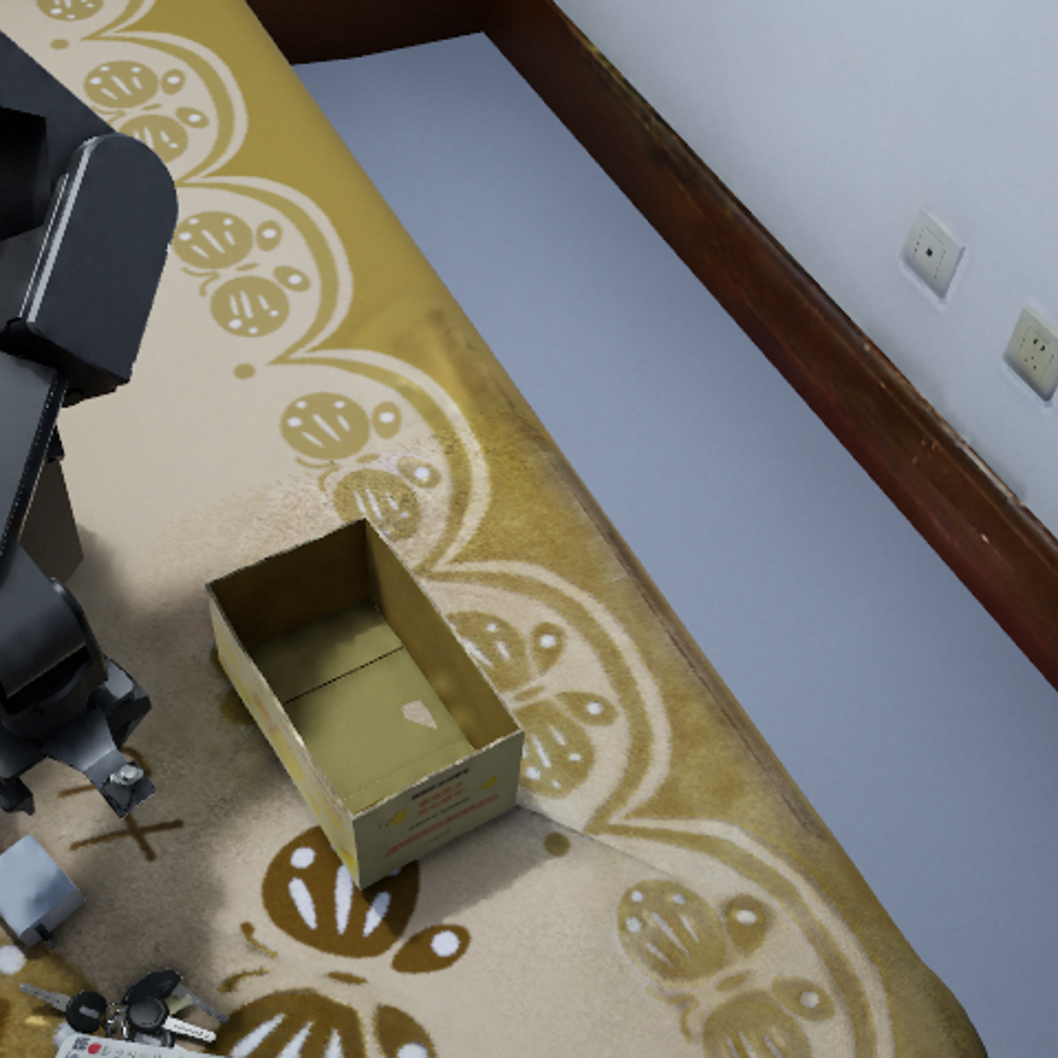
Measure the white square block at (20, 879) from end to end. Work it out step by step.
True span ≈ 6.8 cm
Edge pixels: (0, 855), (58, 925)
Apparent span = √((58 - 0)² + (925 - 855)²) = 91 px
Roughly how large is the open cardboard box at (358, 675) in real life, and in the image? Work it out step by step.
True span ≈ 26.8 cm
Edge pixels: (282, 551), (458, 836)
Apparent span = √((458 - 282)² + (836 - 551)²) = 335 px
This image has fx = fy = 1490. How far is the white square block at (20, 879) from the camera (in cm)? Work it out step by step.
Depth = focal length · true span / apparent span = 1490 · 6.8 / 91 = 111.3 cm
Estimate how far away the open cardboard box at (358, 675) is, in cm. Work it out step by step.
Depth = focal length · true span / apparent span = 1490 · 26.8 / 335 = 119.2 cm
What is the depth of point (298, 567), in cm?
121.3
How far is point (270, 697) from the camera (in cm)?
110.7
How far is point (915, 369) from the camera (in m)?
2.077
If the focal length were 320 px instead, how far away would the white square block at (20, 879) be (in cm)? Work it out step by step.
Depth = focal length · true span / apparent span = 320 · 6.8 / 91 = 23.9 cm
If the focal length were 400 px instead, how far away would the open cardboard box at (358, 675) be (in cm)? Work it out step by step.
Depth = focal length · true span / apparent span = 400 · 26.8 / 335 = 32.0 cm
